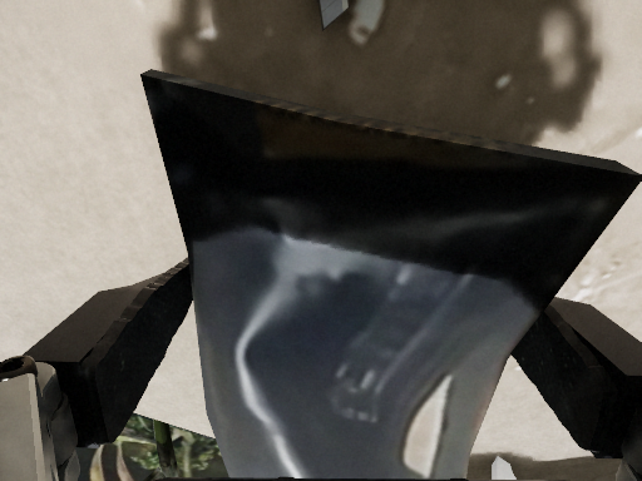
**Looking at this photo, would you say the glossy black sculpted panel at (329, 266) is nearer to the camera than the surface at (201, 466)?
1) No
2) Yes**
2)

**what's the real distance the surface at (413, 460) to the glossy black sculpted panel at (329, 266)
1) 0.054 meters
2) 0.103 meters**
2)

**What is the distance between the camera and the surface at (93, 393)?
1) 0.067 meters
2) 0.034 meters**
1)

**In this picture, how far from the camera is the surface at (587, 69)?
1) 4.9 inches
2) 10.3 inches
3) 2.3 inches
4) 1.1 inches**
1)

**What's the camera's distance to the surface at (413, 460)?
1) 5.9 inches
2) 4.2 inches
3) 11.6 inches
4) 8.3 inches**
1)

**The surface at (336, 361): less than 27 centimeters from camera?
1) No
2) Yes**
2)

